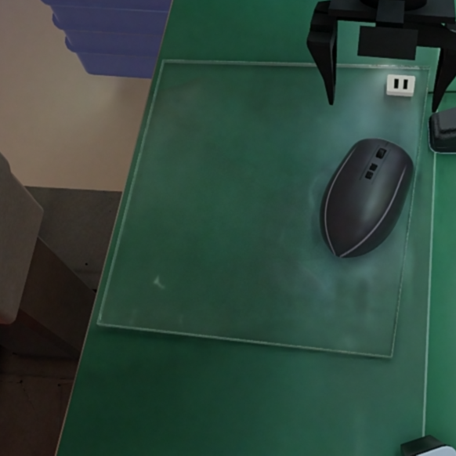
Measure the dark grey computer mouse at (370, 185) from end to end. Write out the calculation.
True size ≈ 12.4 cm
Opposite edges: (336, 255), (392, 142)
Size in pixels = √((392 − 336)² + (255 − 142)²) = 126 px
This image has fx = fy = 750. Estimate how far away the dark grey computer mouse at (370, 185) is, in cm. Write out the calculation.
Depth = focal length × true size / size in pixels = 750 × 12.4 / 126 = 73.8 cm
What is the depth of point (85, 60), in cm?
175.4
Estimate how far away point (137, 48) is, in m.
1.68
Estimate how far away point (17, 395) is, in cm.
122.7
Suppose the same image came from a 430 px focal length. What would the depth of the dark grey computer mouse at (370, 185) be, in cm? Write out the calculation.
Depth = focal length × true size / size in pixels = 430 × 12.4 / 126 = 42.3 cm
